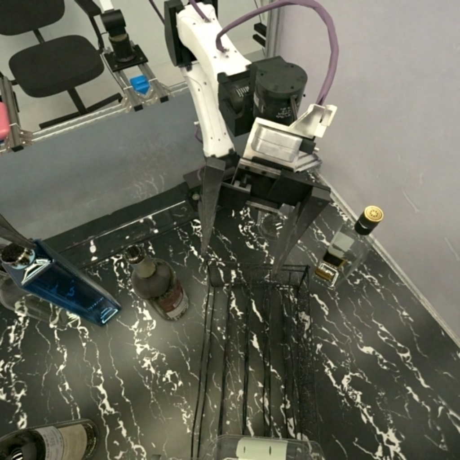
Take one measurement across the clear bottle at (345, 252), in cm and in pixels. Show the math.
Actual size ~ 6.4 cm
Opposite edges: (330, 243), (362, 262)
Size in the image = sqrt((362 - 330)**2 + (262 - 243)**2) = 37 px
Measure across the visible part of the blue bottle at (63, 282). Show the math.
Actual size ~ 7.3 cm
Opposite edges: (49, 302), (76, 267)
Size in the image = sqrt((76 - 49)**2 + (302 - 267)**2) = 44 px
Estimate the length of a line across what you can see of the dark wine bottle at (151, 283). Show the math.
Actual size ~ 7.2 cm
Opposite edges: (139, 296), (170, 265)
Size in the image = sqrt((170 - 139)**2 + (296 - 265)**2) = 44 px
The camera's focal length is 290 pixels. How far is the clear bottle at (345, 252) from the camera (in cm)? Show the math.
Depth = focal length * actual size / size in the image = 290 * 6.4 / 37 = 50.2 cm
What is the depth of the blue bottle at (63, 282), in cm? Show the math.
Depth = focal length * actual size / size in the image = 290 * 7.3 / 44 = 48.1 cm
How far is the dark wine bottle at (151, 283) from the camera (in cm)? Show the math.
Depth = focal length * actual size / size in the image = 290 * 7.2 / 44 = 47.5 cm
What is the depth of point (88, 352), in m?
0.612
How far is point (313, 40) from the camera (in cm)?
69.8
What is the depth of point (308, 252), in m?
0.717
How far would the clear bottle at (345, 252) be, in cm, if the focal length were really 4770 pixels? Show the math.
Depth = focal length * actual size / size in the image = 4770 * 6.4 / 37 = 825.1 cm
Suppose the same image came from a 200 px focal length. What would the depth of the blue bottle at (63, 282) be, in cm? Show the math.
Depth = focal length * actual size / size in the image = 200 * 7.3 / 44 = 33.2 cm
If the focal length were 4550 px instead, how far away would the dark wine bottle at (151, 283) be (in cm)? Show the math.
Depth = focal length * actual size / size in the image = 4550 * 7.2 / 44 = 744.5 cm
